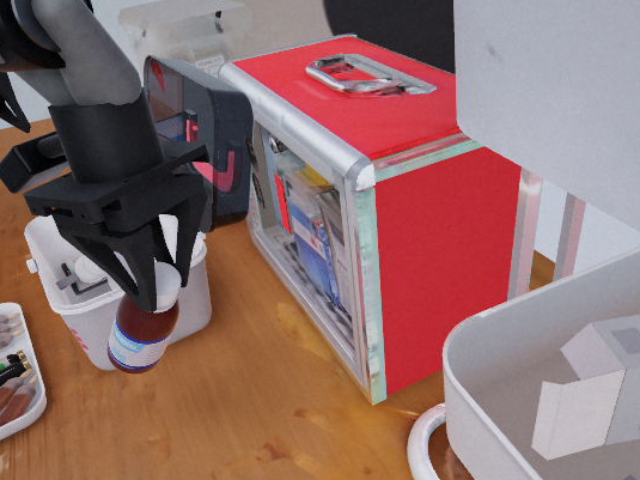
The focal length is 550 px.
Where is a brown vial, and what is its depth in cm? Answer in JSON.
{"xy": [17, 405], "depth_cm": 53.9}
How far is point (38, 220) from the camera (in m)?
0.670
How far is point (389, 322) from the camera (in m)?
0.480
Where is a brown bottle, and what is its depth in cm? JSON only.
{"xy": [140, 338], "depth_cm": 40.7}
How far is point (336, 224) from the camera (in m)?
0.532
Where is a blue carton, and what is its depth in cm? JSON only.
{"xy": [323, 275], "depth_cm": 60.6}
